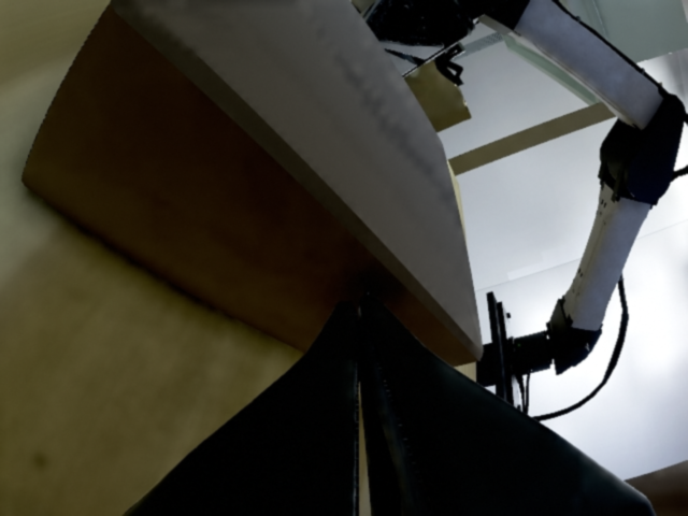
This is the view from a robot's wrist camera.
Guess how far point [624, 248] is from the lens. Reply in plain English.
Somewhere near 0.343 m.
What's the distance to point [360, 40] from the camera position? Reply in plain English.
0.132 m, roughly.
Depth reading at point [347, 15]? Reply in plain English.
0.131 m.
